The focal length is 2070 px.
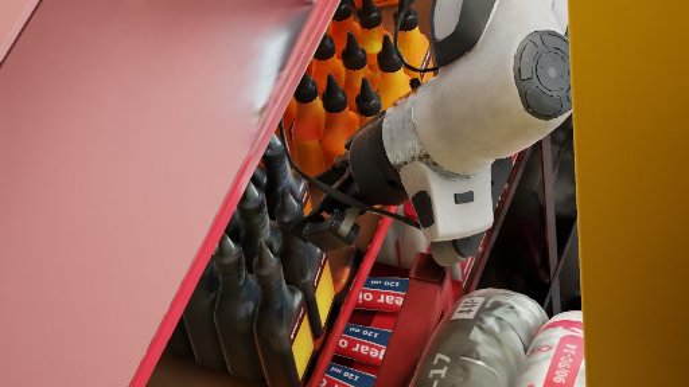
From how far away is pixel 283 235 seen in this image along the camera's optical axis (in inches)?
75.42

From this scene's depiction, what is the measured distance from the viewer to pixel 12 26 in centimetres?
124.7

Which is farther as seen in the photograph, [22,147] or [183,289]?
[22,147]

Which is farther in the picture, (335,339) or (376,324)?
(376,324)

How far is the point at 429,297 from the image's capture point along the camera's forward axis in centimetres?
204.7

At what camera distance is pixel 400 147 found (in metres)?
1.715

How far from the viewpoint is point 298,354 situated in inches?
76.65

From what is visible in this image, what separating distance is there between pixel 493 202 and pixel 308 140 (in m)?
0.334

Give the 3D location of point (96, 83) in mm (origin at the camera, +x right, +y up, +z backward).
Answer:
(-208, 92, -1733)

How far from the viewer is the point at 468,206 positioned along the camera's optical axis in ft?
5.676

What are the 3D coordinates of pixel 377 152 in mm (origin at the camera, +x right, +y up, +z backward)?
(28, 35, -1749)

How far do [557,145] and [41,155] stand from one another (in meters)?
1.512

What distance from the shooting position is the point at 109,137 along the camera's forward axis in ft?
5.554

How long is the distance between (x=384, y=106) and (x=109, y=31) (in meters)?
0.409

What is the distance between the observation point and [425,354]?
1944mm

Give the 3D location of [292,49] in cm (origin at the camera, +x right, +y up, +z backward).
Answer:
(-4.3, 12.1, -173.4)

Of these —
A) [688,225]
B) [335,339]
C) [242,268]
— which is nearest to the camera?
[688,225]

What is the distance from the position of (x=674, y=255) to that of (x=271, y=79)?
35.00 inches

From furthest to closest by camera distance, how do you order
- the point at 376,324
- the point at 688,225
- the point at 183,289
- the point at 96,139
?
the point at 376,324 > the point at 96,139 > the point at 183,289 > the point at 688,225

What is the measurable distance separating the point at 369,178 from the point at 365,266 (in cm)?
30.6

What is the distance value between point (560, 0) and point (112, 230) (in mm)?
410

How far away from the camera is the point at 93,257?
1615 millimetres

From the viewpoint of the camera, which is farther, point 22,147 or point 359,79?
point 359,79
